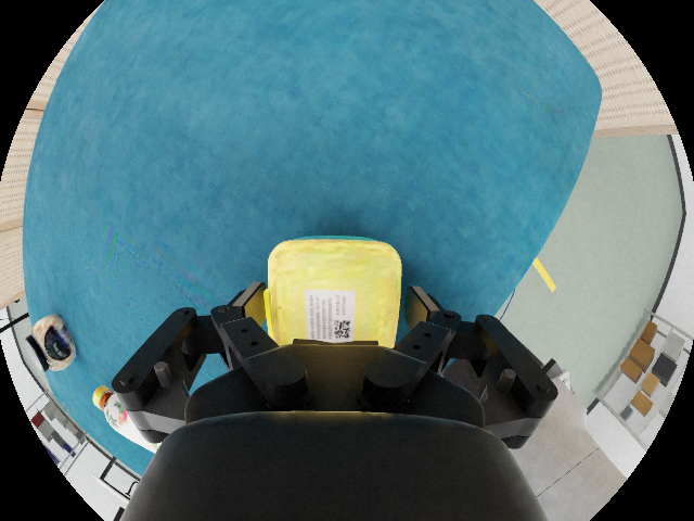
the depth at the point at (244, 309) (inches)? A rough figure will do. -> Approx. 4 inches
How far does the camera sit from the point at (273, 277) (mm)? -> Approx. 117 millimetres
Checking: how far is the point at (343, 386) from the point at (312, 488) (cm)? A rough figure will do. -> Approx. 5 centimetres
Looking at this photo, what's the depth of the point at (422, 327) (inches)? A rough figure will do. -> Approx. 3 inches
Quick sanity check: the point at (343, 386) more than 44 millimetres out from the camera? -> Yes
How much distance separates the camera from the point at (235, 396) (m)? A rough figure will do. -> Approx. 0.05 metres
